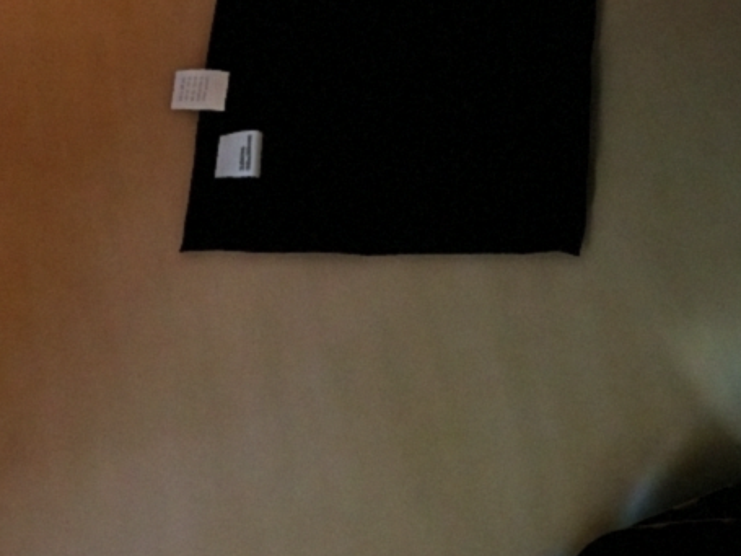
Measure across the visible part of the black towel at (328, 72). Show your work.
Actual span ~ 33.8 cm
Opposite edges: (176, 72), (590, 72)
Span in pixels = 590 - 176 = 414 px
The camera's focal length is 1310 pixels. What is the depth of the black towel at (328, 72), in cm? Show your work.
Distance = focal length * actual span / span in pixels = 1310 * 33.8 / 414 = 107.0 cm
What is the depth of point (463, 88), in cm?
102.1
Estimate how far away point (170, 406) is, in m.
0.97
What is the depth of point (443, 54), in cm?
103.7
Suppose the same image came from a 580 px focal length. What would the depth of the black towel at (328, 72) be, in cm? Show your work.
Distance = focal length * actual span / span in pixels = 580 * 33.8 / 414 = 47.4 cm
